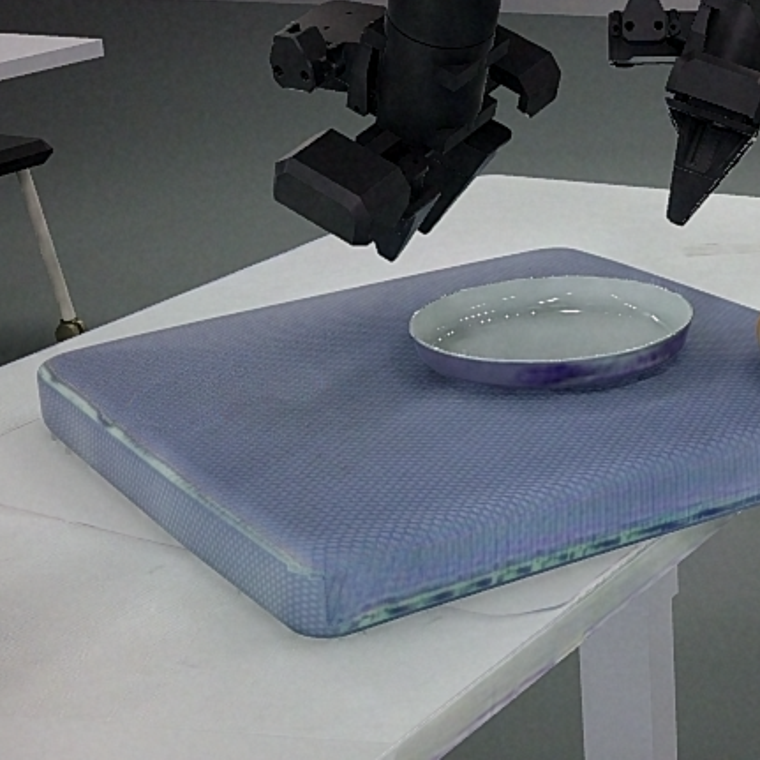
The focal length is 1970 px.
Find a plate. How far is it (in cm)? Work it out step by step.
Pixel: (531, 351)
Edges: (410, 333), (687, 333)
Size in pixels = 687 − 410 = 277 px
Actual size ≈ 18.3 cm
Distance = focal length × actual size / size in pixels = 1970 × 18.3 / 277 = 130.1 cm
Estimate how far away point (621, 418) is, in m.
1.136
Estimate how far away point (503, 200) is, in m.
1.877
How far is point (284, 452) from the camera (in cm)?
111.5
